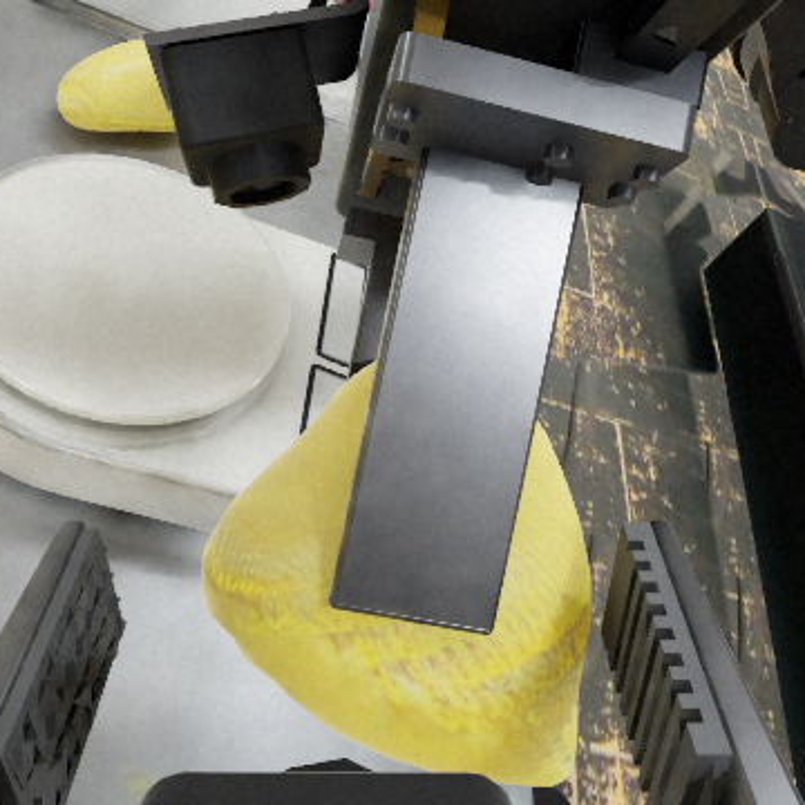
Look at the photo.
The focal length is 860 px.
Operator: Exercise: find the lateral displacement from the fingertips to the surface at (477,81).
Robot: 14 mm right
Operator: fingertips to the surface at (209,531) under 550 mm? Yes or no?
Robot: Yes
Operator: fingertips to the surface at (582,7) under 100 mm? Yes or no?
Robot: Yes
Operator: Estimate how much forward motion is left before the fingertips draw level with the surface at (477,81).
Robot: Roughly 9 mm
